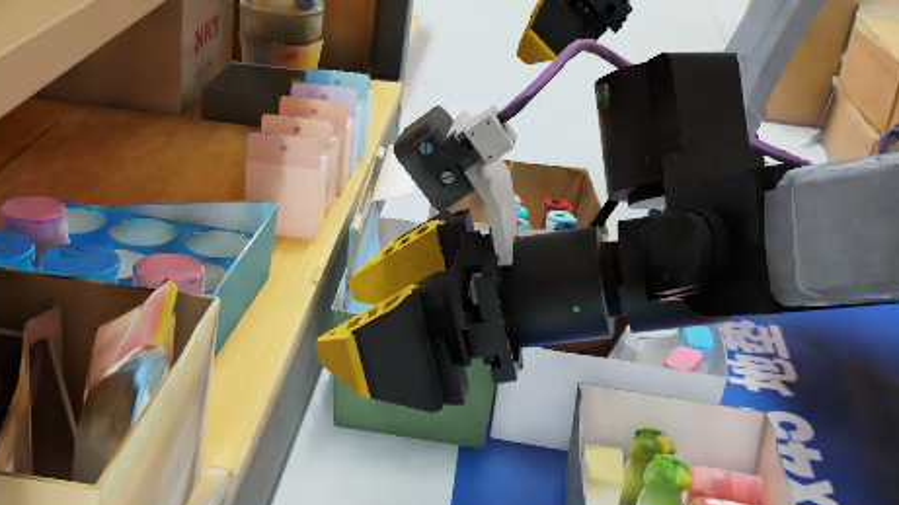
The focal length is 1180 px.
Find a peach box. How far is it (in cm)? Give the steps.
Location: (279, 158)
Edge pixels: (280, 235), (289, 136)
Apparent size = √((289 − 280)² + (235 − 136)²) = 99 px
True size ≈ 7.7 cm
Depth = focal length × true size / apparent size = 1180 × 7.7 / 99 = 91.8 cm
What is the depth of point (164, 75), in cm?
112.0
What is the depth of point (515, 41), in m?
2.00
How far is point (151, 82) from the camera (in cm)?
112.6
